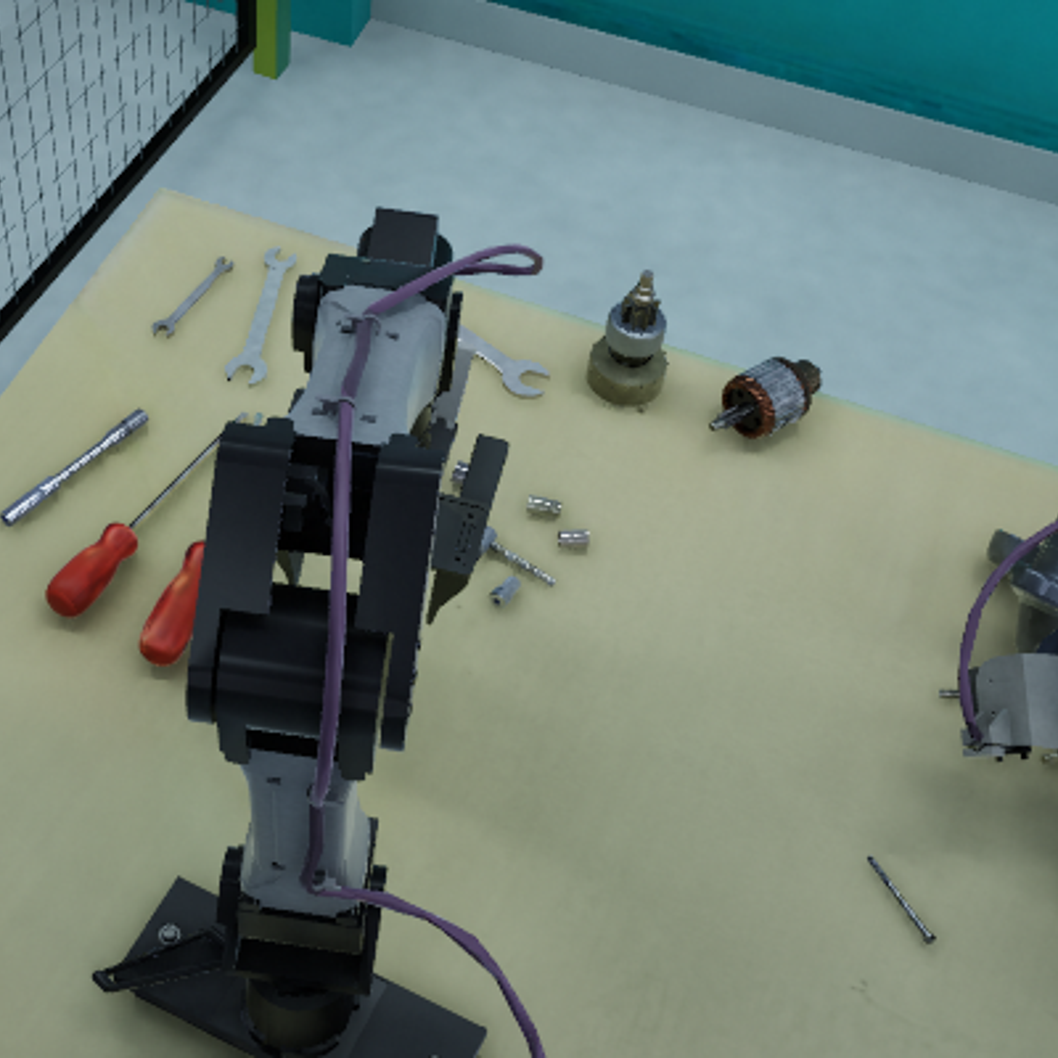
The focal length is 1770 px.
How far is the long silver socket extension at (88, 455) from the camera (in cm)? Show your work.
True size ≈ 13.8 cm
Edges: (2, 521), (145, 412)
Size in pixels = sqrt((145 - 2)^2 + (521 - 412)^2) = 180 px
Distance from the camera = focal length * true size / size in pixels = 1770 * 13.8 / 180 = 135.7 cm
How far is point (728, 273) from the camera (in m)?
2.603
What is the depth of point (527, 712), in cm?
119.4
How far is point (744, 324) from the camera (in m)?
2.537
